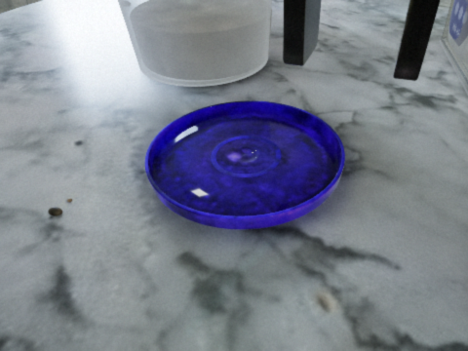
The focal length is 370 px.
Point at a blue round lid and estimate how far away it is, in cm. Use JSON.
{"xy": [203, 157], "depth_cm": 16.6}
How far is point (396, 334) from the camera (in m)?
0.106
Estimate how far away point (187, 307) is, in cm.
11.3
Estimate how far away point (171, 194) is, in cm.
14.9
